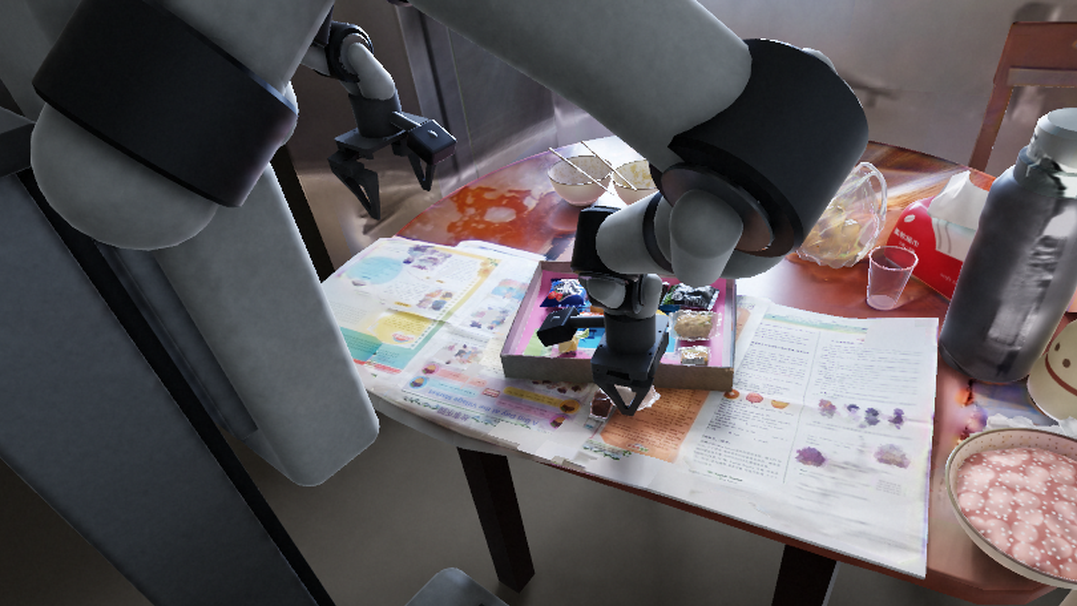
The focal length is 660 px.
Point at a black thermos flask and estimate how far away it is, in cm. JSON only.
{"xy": [1048, 253], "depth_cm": 68.7}
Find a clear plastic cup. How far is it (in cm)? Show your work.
Position in the image: (898, 259)
Edge pixels: (890, 309), (894, 245)
Span in pixels = sqrt((894 - 890)^2 + (309 - 245)^2) = 64 px
Actual span: about 8.8 cm
Depth = focal length * actual span / span in pixels = 660 * 8.8 / 64 = 90.8 cm
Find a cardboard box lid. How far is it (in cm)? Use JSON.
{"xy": [567, 371], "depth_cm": 86.7}
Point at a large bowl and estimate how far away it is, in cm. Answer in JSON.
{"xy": [1048, 477], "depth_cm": 64.4}
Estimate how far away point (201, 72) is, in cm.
28.6
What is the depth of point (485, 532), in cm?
137.2
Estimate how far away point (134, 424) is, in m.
0.462
